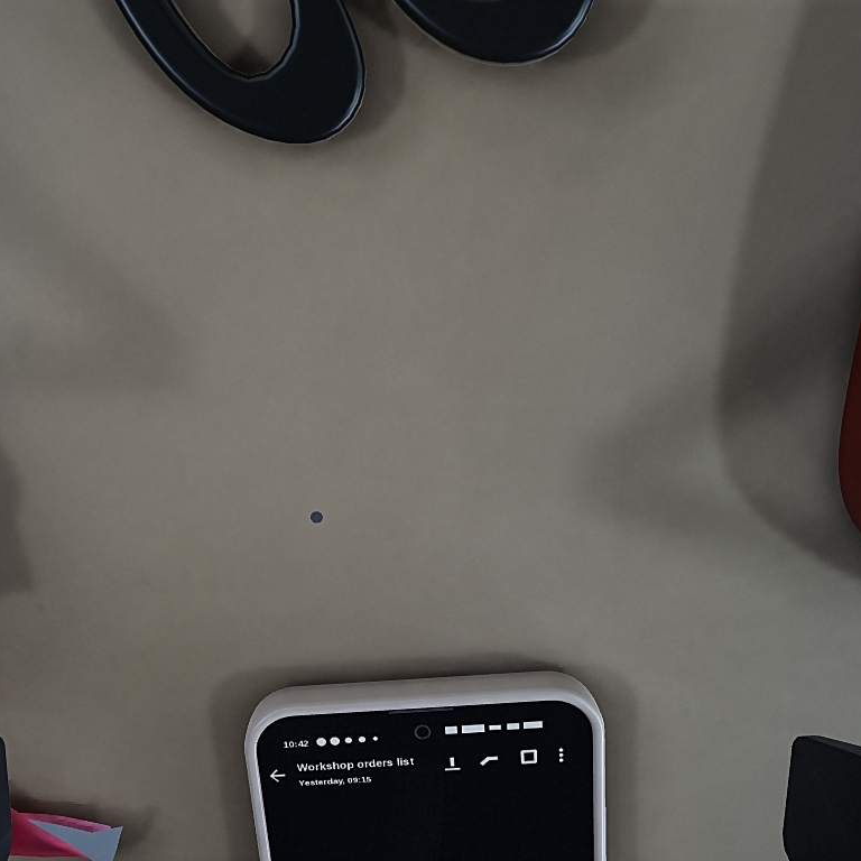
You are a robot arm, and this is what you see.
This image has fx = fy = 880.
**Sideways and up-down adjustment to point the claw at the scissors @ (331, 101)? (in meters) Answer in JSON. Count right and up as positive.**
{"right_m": -0.009, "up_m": 0.086}

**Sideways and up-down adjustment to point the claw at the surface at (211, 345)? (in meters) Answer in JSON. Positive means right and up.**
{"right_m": -0.034, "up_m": 0.041}

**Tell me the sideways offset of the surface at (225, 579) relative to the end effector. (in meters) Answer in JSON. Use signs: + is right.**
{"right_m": -0.034}

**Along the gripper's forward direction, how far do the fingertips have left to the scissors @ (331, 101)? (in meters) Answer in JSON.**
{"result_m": 0.075}

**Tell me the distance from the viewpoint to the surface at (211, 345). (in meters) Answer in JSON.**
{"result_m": 0.180}

